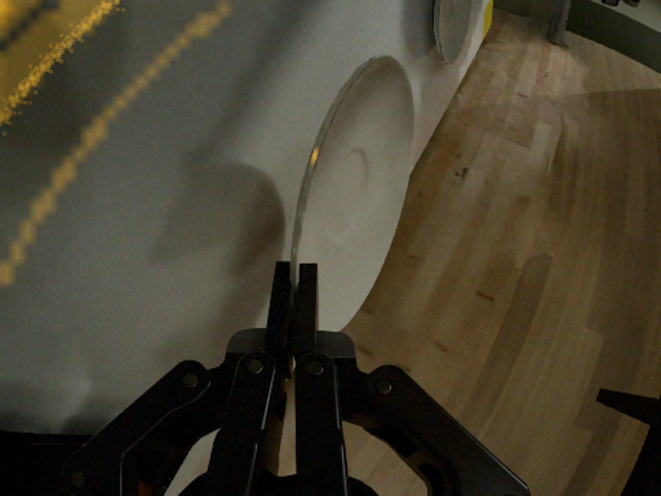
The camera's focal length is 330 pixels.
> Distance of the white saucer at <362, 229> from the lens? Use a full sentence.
The white saucer at <362, 229> sits 204 millimetres from the camera.
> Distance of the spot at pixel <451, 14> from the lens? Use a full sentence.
From the viewpoint of this photo, the spot at pixel <451, 14> is 339 millimetres away.
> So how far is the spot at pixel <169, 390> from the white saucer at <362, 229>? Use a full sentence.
The straight-line distance between the spot at pixel <169, 390> and the white saucer at <362, 229> is 150 millimetres.
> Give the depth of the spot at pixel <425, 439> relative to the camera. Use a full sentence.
The camera is separated from the spot at pixel <425, 439> by 71 millimetres.
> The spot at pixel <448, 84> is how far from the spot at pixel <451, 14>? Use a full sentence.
The straight-line distance between the spot at pixel <451, 14> and the spot at pixel <448, 84> is 140 millimetres.
